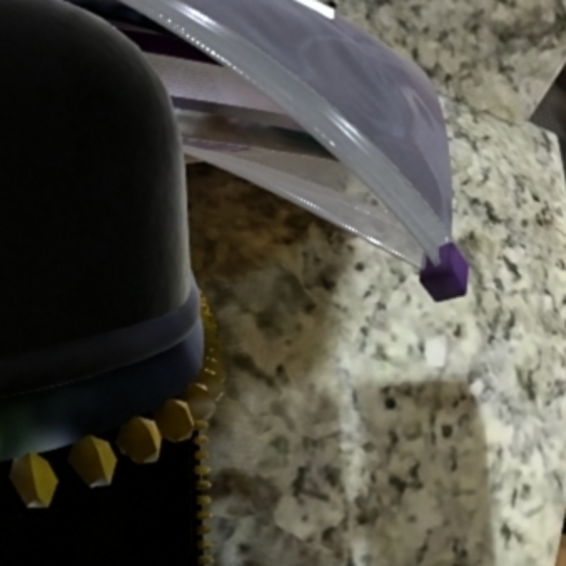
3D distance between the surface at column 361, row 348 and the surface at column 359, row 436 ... 0.03 m
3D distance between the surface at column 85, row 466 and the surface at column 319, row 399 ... 0.12 m
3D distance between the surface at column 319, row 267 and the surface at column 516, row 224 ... 0.09 m
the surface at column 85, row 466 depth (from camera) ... 0.02 m
